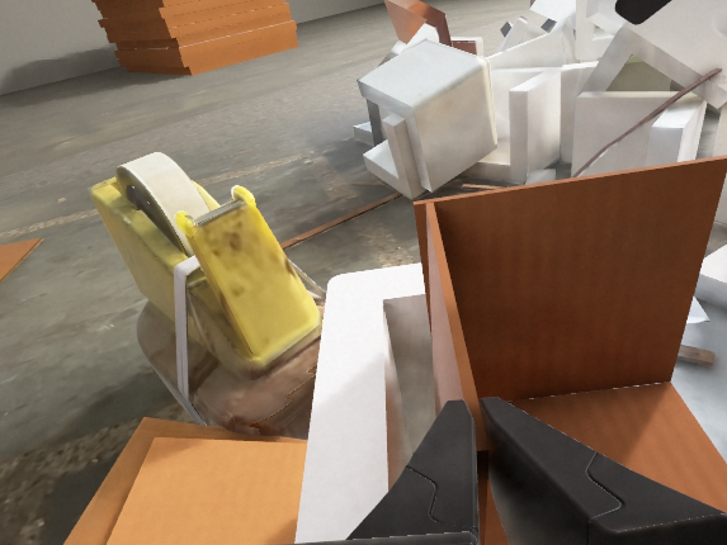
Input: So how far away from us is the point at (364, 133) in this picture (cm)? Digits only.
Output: 122.1
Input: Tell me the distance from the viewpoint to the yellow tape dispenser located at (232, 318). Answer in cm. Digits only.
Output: 35.2
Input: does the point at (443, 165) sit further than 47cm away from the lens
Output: yes
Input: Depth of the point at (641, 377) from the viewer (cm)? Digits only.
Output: 24.3
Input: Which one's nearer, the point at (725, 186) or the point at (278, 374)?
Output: point at (278, 374)
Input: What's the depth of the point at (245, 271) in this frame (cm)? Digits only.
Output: 34.7
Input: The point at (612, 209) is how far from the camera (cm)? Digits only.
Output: 19.4
